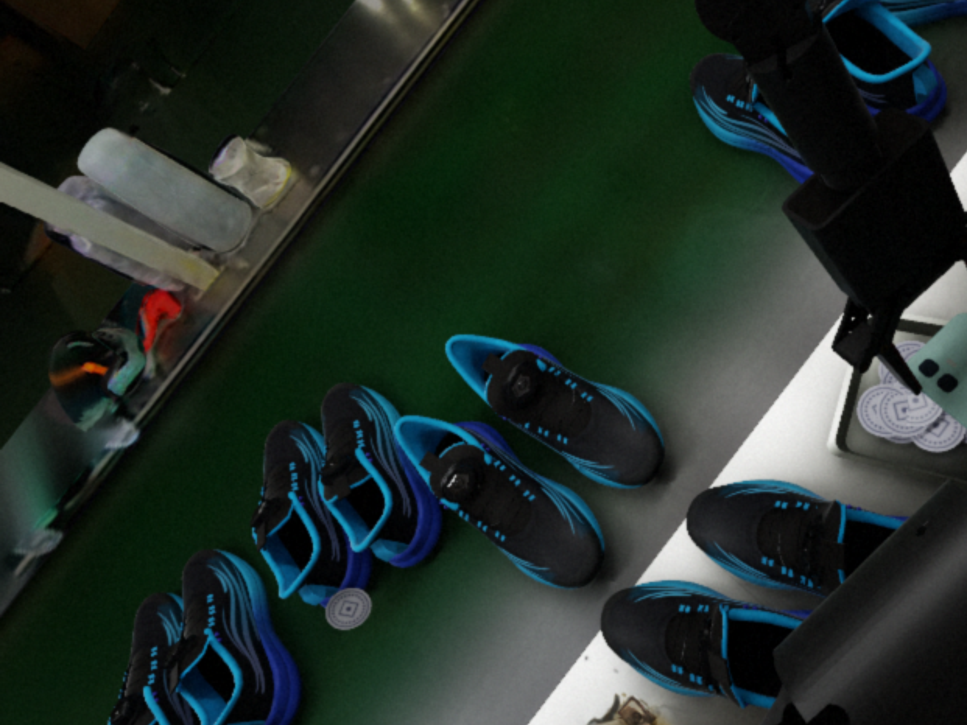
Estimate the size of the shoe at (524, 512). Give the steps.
Physical size ≈ 27.4 cm
Edge pixels: (405, 415), (598, 572)
Apparent size = √((598 - 405)² + (572 - 415)²) = 249 px
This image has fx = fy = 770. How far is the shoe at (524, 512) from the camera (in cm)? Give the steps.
Distance from the camera = focal length × physical size / apparent size = 770 × 27.4 / 249 = 84.7 cm
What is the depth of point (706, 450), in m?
0.823
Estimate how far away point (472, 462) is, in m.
0.806
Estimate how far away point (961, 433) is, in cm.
71.3
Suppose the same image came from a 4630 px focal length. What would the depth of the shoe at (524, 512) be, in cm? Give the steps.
Distance from the camera = focal length × physical size / apparent size = 4630 × 27.4 / 249 = 509.5 cm
